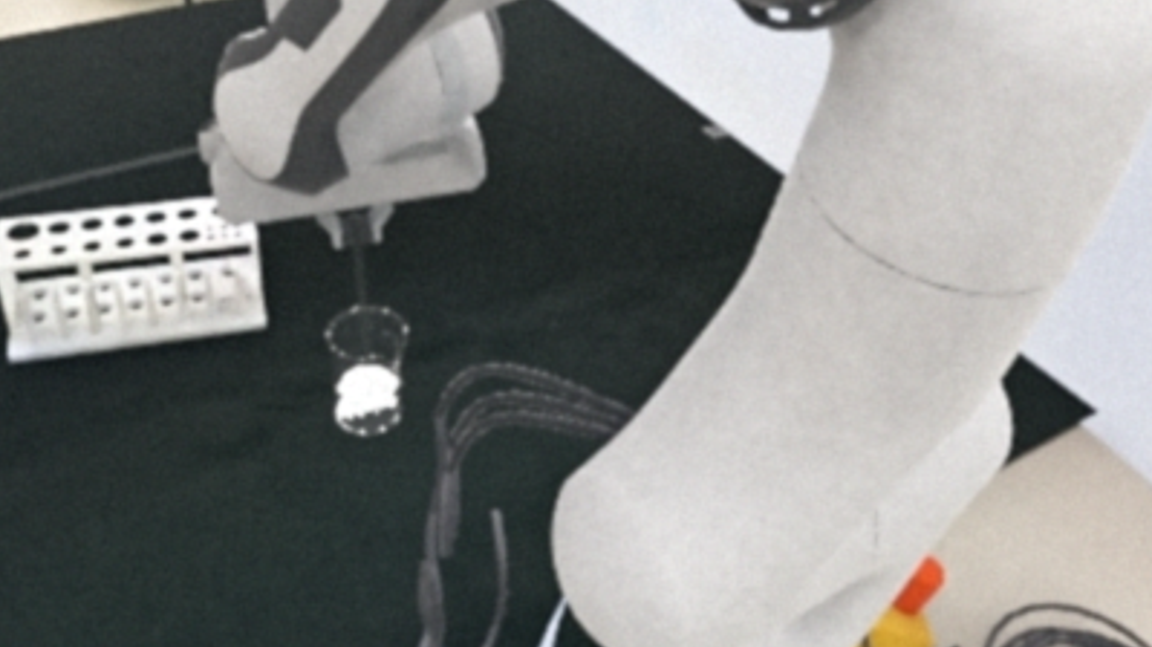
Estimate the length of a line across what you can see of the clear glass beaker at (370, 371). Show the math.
True span: about 6.0 cm
Edge pixels: (332, 371), (403, 371)
Apparent span = 403 - 332 = 71 px
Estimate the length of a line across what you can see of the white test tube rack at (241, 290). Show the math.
True span: about 13.3 cm
Edge pixels: (120, 208), (135, 346)
Apparent span = sqrt((135 - 120)^2 + (346 - 208)^2) = 139 px
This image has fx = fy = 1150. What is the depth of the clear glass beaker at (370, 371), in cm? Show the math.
Distance = focal length * true span / apparent span = 1150 * 6.0 / 71 = 97.2 cm
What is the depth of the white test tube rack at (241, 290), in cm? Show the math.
Distance = focal length * true span / apparent span = 1150 * 13.3 / 139 = 110.0 cm
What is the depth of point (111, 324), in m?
1.095
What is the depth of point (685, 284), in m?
1.239
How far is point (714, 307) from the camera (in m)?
1.214
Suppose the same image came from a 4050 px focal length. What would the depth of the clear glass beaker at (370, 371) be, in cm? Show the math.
Distance = focal length * true span / apparent span = 4050 * 6.0 / 71 = 342.3 cm
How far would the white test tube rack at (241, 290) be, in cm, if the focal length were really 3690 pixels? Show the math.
Distance = focal length * true span / apparent span = 3690 * 13.3 / 139 = 353.1 cm
